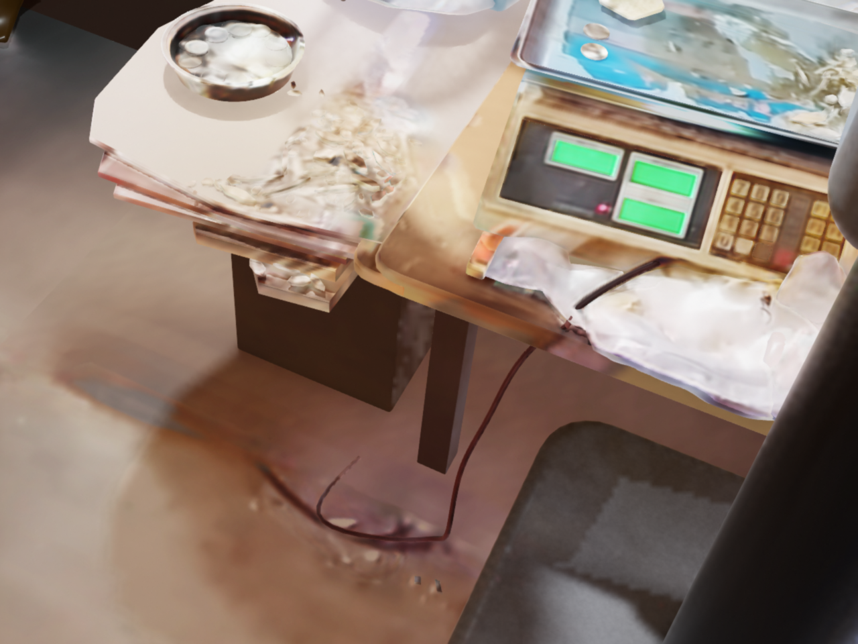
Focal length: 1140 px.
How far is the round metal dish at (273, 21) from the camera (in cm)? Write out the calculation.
True size ≈ 14.5 cm
Edge pixels: (162, 52), (304, 52)
Size in the image = 304 - 162 = 142 px
Distance = focal length · true size / size in the image = 1140 · 14.5 / 142 = 116.4 cm
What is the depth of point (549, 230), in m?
1.010
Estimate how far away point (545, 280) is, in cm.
100.7
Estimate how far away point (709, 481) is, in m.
1.136
